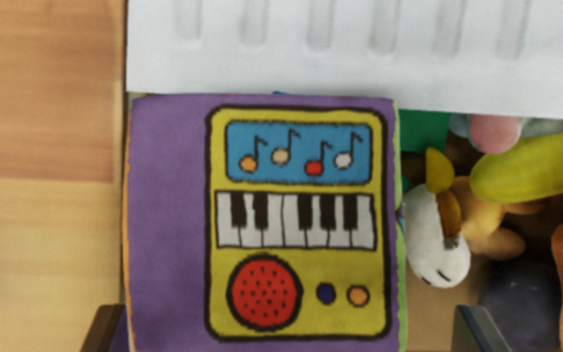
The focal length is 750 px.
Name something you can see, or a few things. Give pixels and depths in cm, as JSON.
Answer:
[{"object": "colourful fabric toy cube", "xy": [283, 266], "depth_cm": 20.4}]

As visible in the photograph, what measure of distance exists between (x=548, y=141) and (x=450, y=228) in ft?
0.166

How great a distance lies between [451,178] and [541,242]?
0.236 feet

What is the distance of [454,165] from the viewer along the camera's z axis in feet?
1.086

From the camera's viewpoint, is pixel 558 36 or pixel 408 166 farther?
pixel 408 166

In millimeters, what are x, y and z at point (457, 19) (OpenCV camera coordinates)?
(49, -44, 216)

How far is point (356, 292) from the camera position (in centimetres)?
20.5

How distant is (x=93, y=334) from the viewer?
6.88 inches

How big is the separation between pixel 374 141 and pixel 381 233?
0.025 meters

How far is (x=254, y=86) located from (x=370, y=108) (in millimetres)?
33

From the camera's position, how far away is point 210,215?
208mm

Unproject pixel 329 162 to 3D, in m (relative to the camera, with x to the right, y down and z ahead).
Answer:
(0.013, -0.004, 0.208)

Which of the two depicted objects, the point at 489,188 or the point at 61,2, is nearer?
the point at 61,2

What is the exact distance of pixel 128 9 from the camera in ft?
0.693

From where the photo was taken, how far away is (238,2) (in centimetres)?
20.8

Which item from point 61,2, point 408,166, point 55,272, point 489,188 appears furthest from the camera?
point 408,166

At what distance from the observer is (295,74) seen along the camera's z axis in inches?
8.47

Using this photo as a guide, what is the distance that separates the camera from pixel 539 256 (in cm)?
34.0
